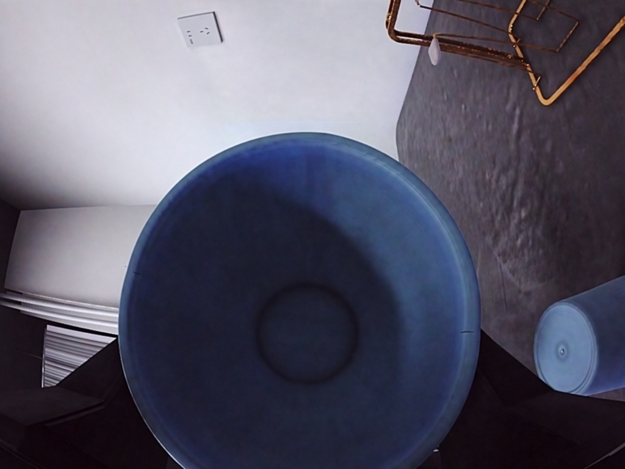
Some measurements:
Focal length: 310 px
Operator: what is distance between pixel (318,105) and the gold wire cup holder near (435,44)
In cm, please. Just the number.
Robot: 65.7
Operator: checking depth order, the gold wire cup holder near (435,44) or the blue cup near (267,321) nearer the camera?
Robot: blue cup
Operator: What's the depth to pixel (561,213) (cm)? Just the number.
Robot: 24.3
Operator: Is the camera closer to pixel (555,449) than to pixel (247,44)?
Robot: yes
Operator: So is pixel (318,105) further from the camera than 60 centimetres, would you say?
Robot: yes
Operator: i need the depth for pixel (326,137)
In cm, please. Just the number.
Robot: 7.5
